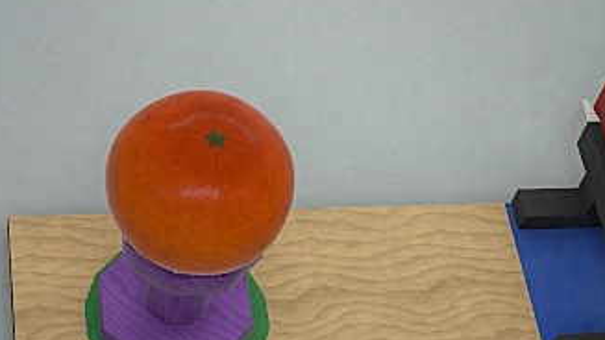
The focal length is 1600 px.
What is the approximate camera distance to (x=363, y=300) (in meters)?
0.724

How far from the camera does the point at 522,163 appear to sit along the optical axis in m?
0.802

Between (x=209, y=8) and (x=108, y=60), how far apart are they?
0.065 m

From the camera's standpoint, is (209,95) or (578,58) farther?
(578,58)

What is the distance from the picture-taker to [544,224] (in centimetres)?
76.2

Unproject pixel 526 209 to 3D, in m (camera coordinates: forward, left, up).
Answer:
(0.756, -0.106, -0.019)

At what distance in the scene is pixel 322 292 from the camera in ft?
2.370

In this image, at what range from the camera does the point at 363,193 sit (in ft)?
2.535

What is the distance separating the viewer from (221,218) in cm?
59.3

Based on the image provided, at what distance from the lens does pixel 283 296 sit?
71.8 cm

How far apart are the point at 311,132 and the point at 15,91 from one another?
144mm

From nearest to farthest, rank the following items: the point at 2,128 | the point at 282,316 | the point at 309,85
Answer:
the point at 282,316 < the point at 2,128 < the point at 309,85

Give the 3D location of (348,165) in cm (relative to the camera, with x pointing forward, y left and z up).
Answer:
(78.1, -2.3, 0.2)

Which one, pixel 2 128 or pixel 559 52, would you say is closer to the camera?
pixel 2 128

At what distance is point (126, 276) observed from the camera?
0.695m

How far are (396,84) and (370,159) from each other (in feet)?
0.173

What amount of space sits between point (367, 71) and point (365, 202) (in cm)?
8.3

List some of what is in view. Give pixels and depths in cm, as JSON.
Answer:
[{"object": "orange", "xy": [193, 206], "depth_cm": 59.1}]
